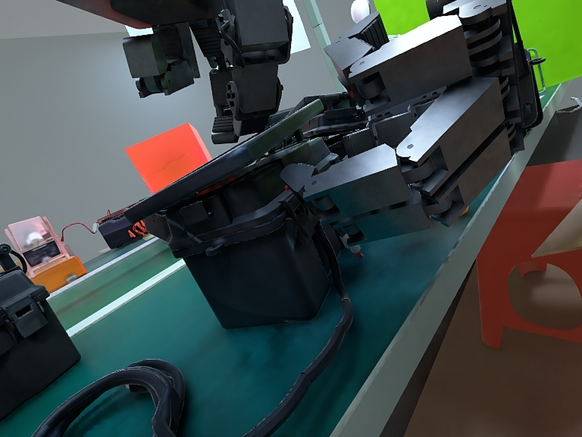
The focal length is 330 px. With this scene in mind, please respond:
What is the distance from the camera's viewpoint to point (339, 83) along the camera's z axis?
157.4cm

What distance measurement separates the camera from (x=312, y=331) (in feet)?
0.714

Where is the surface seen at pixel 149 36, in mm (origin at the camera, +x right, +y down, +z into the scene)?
(-101, -130, 235)

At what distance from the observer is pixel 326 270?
27.9cm

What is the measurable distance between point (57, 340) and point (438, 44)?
1.271 ft

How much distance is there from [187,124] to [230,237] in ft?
3.236

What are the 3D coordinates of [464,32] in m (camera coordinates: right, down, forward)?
(0.080, -0.086, 0.153)

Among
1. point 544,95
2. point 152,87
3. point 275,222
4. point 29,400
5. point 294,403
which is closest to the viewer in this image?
point 294,403

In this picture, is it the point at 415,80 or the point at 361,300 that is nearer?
the point at 415,80

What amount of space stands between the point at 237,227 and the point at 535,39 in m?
0.766

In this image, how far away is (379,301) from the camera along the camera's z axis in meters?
0.219

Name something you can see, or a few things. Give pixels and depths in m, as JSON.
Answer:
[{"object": "black cable coil", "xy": [61, 418], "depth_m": 0.212}]

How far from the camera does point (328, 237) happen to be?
298 mm

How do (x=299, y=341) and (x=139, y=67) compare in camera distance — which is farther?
(x=139, y=67)

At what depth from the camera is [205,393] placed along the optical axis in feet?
0.667

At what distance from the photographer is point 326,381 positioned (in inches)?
6.78

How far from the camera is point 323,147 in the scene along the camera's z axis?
1.069ft

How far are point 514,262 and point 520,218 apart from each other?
0.134m
